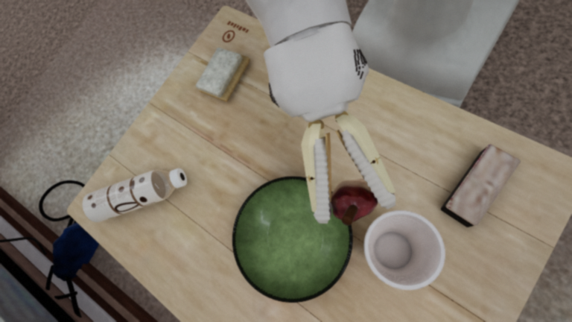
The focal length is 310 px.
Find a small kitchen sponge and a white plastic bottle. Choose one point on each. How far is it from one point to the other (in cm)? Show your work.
Small kitchen sponge: at (217, 84), depth ≈ 66.3 cm
White plastic bottle: at (155, 192), depth ≈ 59.2 cm
Gap in the image plane ≈ 24.7 cm
Depth gap = 66.3 − 59.2 = 7.1 cm
Distance = √(gap in the image plane² + depth gap²) = √(24.7² + 7.1²) = 25.7 cm
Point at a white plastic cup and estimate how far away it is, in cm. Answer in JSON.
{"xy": [412, 258], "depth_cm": 50.6}
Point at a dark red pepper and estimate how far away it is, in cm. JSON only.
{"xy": [345, 204], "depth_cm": 29.3}
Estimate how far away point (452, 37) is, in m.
0.760
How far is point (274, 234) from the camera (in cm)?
56.7
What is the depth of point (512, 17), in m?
1.074
